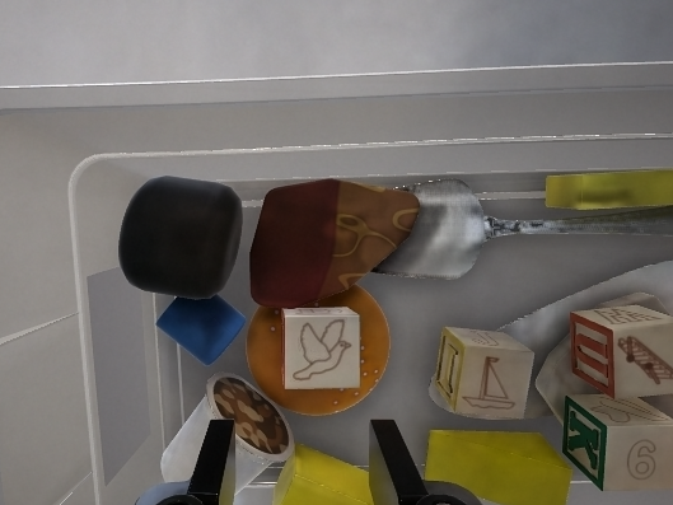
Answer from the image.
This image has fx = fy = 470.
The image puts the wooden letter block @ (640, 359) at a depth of 8.0 inches.
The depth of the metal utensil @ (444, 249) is 9.1 inches.
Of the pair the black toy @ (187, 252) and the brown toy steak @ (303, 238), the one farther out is the brown toy steak.
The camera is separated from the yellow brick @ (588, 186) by 8.1 inches.
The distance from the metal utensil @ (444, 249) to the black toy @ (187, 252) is 4.8 inches.
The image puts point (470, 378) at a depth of 8.2 inches.
